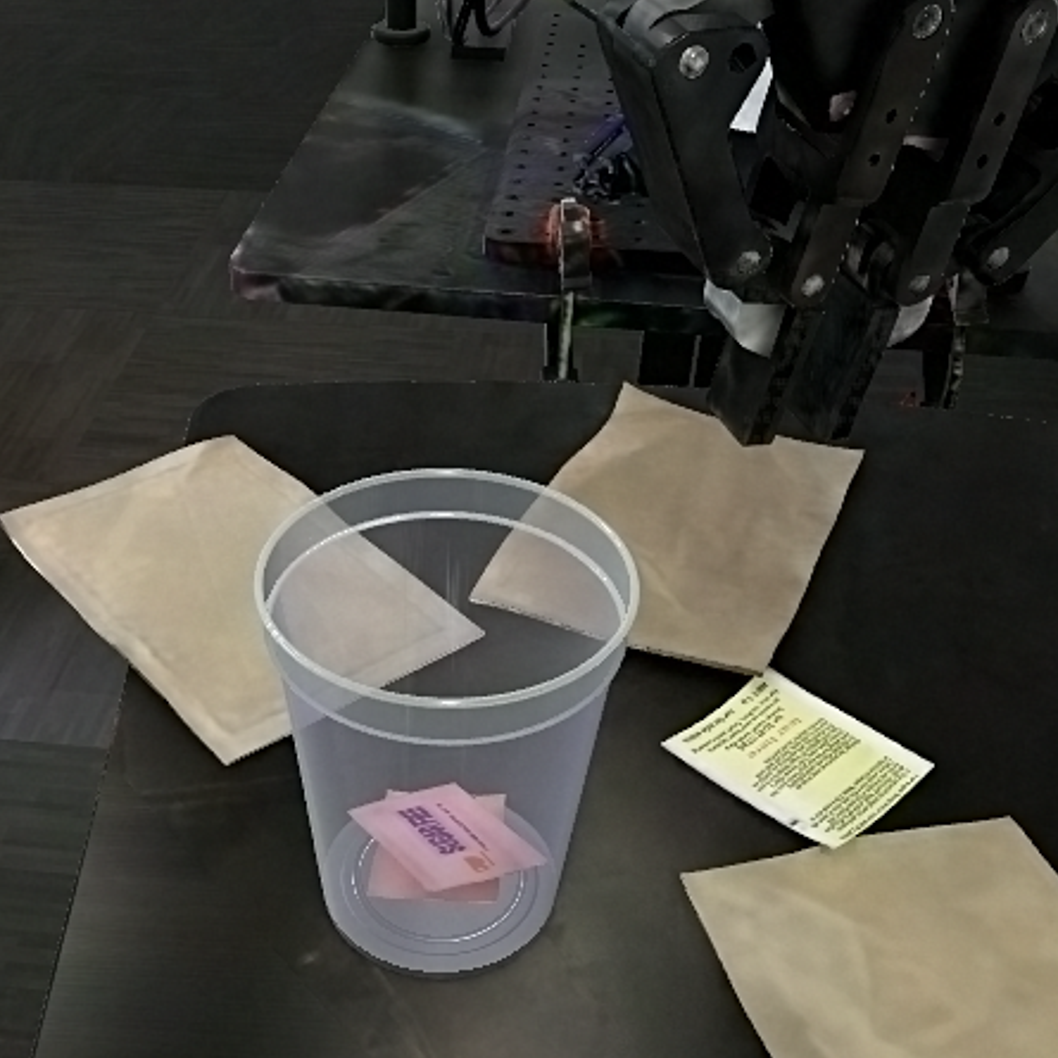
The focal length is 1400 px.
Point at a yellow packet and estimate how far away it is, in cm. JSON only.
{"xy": [761, 766], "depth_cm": 43.6}
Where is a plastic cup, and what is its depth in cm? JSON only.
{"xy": [383, 640], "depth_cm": 39.3}
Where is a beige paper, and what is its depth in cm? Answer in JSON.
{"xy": [968, 1052], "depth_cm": 35.9}
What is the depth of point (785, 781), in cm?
43.0
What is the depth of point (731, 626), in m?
0.49
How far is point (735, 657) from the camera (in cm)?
47.1
